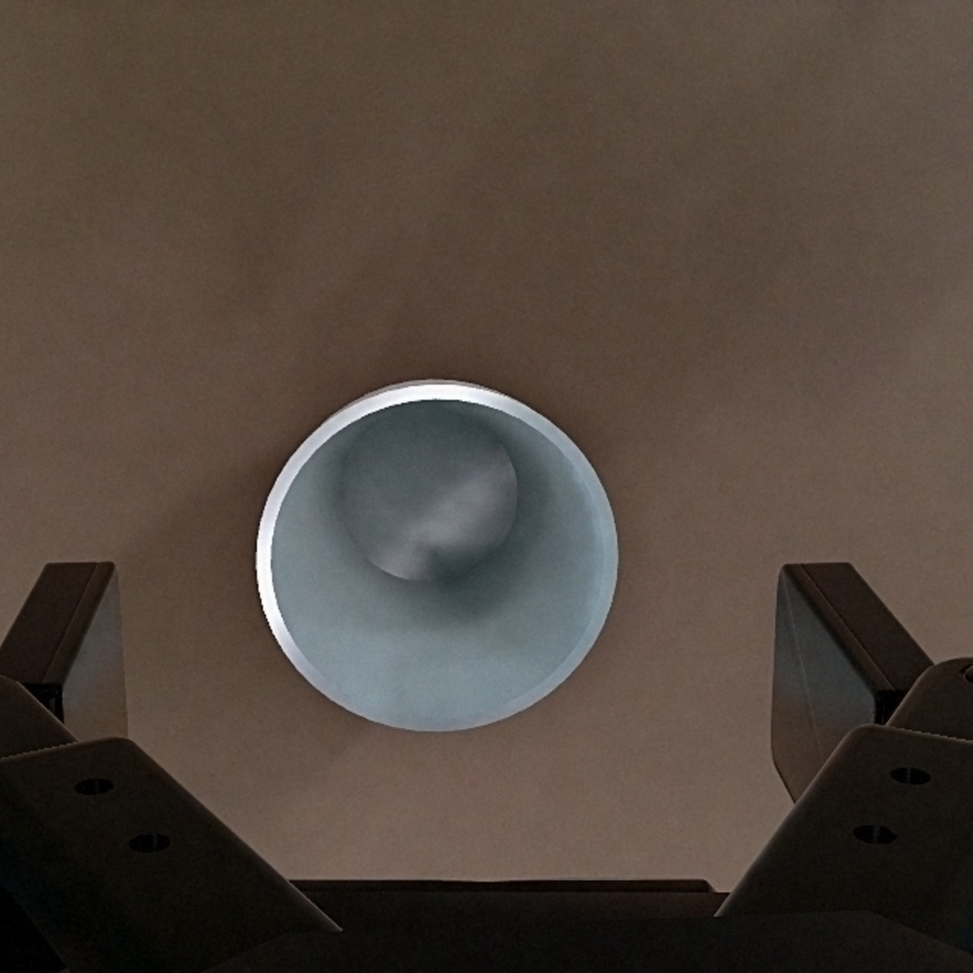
Operator: Is it a move to the right to line the TCP up with point <818, 549>? True or false?
Robot: true
Operator: What's the lateral misalignment of the round open container relative to the jaws? Measure in millimetres. Just the number. Positive means right.
Robot: -8
Operator: What is the forward (approach-axis) distance from the jaw tips to the round open container? Measure in millimetres. Just the number.
Robot: 69
